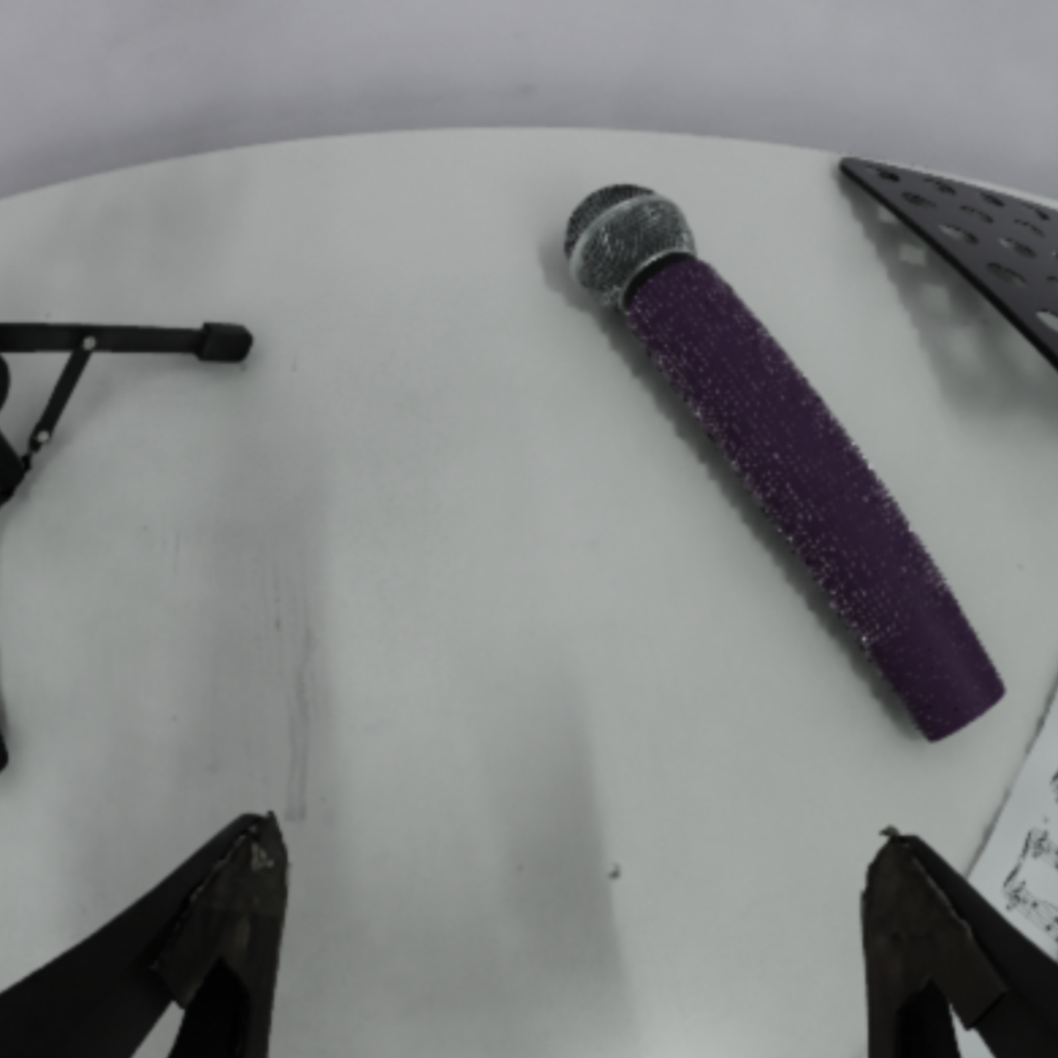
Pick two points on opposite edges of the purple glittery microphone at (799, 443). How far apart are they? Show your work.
Actual size ≈ 3.8 cm
Opposite edges: (745, 485), (835, 417)
Size in the image = √((835 − 745)² + (485 − 417)²) = 113 px
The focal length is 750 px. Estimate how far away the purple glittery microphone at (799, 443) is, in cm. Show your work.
Distance from the camera = focal length × actual size ÷ size in the image = 750 × 3.8 ÷ 113 = 25.2 cm
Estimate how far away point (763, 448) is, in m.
0.231
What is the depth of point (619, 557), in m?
0.240
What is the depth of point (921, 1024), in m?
0.083
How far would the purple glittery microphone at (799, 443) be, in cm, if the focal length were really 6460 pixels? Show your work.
Distance from the camera = focal length × actual size ÷ size in the image = 6460 × 3.8 ÷ 113 = 217.2 cm
